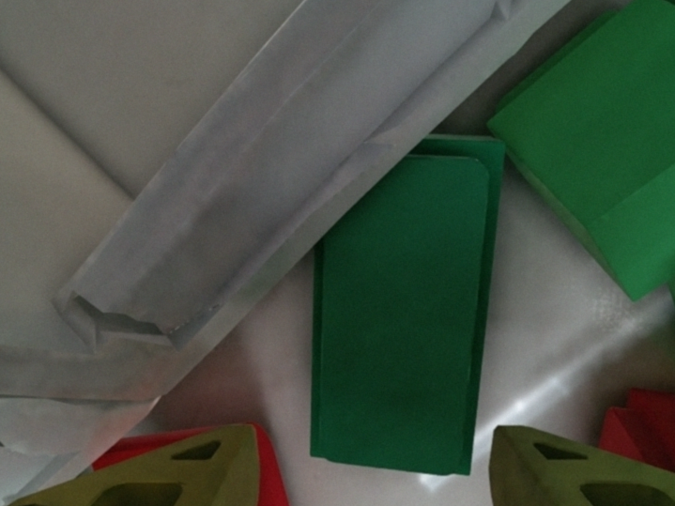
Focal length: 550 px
Range to the spot at (x=586, y=410) (m)? No need to be exact.

Roughly 0.12 m.

what is the distance from camera to the spot at (x=245, y=52) minus the distance to the spot at (x=183, y=299)
(in m) No need to be exact.

Roughly 0.02 m farther from the camera.

Of the spot at (x=27, y=111) and the spot at (x=461, y=230), is the latter farther from the camera?

no

Tell me how far into the scene the long green toy brick at (x=432, y=287) sits, measured from the camera. (in m) No need to be exact.

Around 0.09 m.

i need the depth for the spot at (x=44, y=222)
(in m) No need to be exact.

The camera is 0.09 m from the spot at (x=44, y=222).

Let me check the distance from the spot at (x=586, y=410) to the spot at (x=327, y=259). (in m) No need to be exact.

The distance is about 0.07 m.

